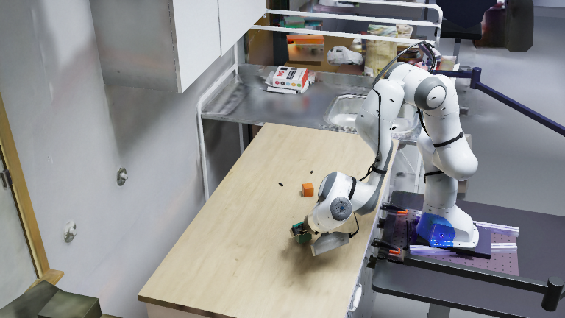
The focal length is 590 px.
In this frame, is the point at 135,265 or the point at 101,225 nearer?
the point at 101,225

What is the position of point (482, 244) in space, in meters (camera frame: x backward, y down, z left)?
(-2.128, 0.307, -0.725)

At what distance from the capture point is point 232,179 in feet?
7.99

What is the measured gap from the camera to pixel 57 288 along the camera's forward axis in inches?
60.82

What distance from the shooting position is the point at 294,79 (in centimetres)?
311.4

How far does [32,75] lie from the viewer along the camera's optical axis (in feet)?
5.74

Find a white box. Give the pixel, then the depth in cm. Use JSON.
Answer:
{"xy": [296, 79], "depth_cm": 311.9}

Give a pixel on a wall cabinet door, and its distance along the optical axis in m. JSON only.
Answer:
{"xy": [194, 37], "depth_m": 2.096}

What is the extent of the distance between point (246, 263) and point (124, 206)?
682mm

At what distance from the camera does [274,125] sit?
9.332 ft

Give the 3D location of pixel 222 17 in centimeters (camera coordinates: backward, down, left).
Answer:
(-233.1, -56.1, 23.8)

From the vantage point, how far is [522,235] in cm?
222.4

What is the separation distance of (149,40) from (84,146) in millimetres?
439

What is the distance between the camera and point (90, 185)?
83.86 inches

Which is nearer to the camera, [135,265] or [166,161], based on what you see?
[135,265]

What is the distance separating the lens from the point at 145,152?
251.1cm

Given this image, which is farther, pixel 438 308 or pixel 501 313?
pixel 438 308

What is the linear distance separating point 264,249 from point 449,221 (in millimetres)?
660

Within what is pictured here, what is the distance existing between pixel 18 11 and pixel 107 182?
2.530 ft
